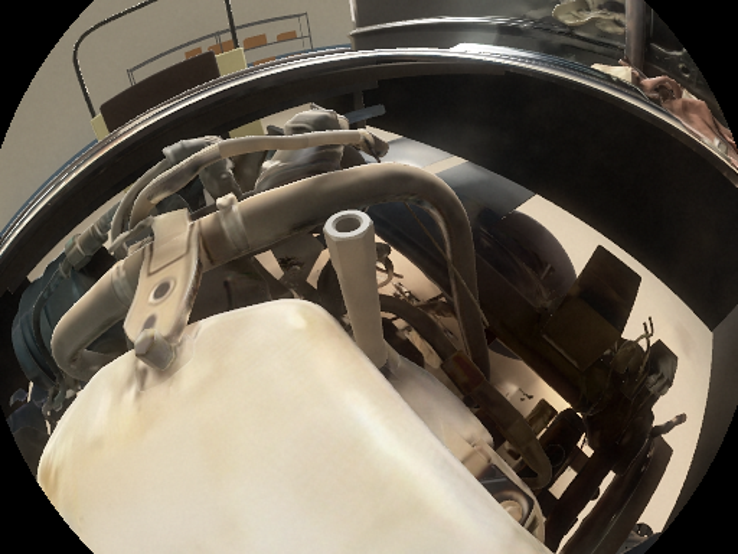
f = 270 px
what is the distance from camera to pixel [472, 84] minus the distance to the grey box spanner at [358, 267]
0.384 m

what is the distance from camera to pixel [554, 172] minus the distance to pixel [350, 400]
0.370 m

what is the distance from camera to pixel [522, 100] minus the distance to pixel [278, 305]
0.315 m

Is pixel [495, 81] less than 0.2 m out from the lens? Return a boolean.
false

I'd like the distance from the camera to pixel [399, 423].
0.048 m

